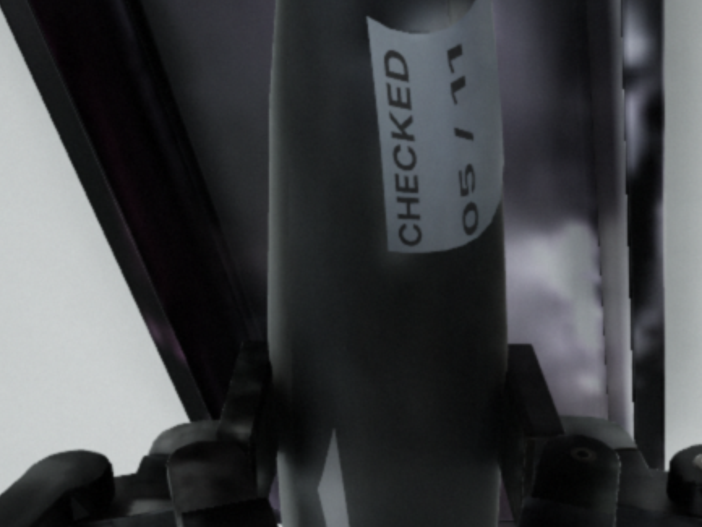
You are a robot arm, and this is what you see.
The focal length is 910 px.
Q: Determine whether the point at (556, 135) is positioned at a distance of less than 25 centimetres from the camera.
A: yes
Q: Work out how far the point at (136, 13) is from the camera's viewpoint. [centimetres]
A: approx. 19.6 centimetres
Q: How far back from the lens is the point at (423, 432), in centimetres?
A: approx. 16.5 centimetres
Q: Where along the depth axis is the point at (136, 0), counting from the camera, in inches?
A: approx. 7.7 inches
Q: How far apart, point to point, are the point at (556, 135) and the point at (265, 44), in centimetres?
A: approx. 6.6 centimetres
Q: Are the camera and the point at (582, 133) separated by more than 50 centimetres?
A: no
